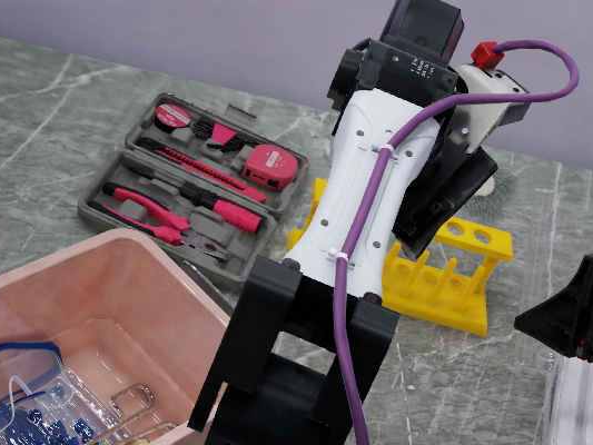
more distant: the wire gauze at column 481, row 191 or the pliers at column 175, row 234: wire gauze
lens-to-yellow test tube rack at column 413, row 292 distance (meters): 1.50
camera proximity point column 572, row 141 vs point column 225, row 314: point column 225, row 314
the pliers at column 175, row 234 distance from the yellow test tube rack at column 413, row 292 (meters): 0.28
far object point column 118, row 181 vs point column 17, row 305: point column 118, row 181
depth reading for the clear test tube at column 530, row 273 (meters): 1.33
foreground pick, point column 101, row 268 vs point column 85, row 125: point column 101, row 268
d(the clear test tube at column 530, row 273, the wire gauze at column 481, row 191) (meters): 0.37
